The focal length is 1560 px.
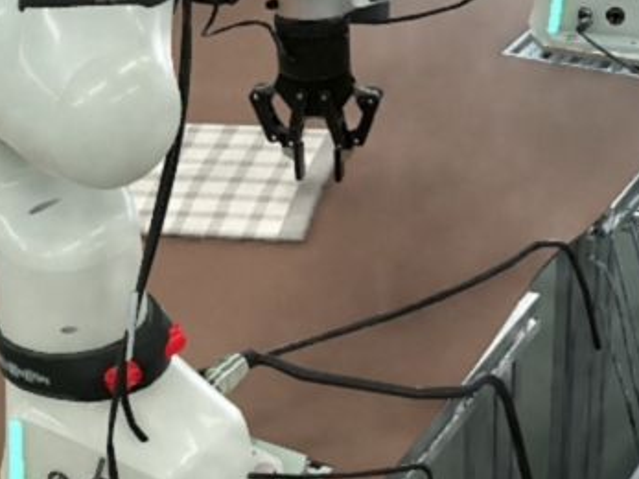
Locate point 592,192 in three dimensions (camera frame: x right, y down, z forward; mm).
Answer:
(284, -49, 1638)

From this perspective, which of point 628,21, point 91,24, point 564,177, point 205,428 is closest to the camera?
point 91,24

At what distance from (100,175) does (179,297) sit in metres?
0.52

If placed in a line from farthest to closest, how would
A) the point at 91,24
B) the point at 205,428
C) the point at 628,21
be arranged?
the point at 628,21, the point at 205,428, the point at 91,24

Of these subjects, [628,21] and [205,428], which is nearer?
[205,428]

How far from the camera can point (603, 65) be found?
194.3 cm

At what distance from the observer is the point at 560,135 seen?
1762 mm

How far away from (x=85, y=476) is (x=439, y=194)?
63.5 centimetres

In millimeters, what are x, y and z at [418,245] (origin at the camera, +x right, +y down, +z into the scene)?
(99, 6, 1554)

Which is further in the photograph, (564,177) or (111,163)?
(564,177)

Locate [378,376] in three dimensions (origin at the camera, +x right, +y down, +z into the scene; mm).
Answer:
(51, 119, 1355)

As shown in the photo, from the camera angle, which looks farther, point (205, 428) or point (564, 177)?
point (564, 177)

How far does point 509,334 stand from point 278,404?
0.23m

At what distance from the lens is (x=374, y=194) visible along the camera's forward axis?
1656mm

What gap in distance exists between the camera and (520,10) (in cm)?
210.8

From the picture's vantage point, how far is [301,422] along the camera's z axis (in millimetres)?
1299

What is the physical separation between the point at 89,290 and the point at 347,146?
0.59 metres

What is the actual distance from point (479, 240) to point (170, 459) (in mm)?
542

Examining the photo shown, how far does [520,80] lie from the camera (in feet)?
6.24

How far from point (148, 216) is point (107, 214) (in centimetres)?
52.6

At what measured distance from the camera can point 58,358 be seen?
1.10 metres

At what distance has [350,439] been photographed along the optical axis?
127.6 centimetres

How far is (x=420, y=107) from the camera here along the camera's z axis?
1845 mm
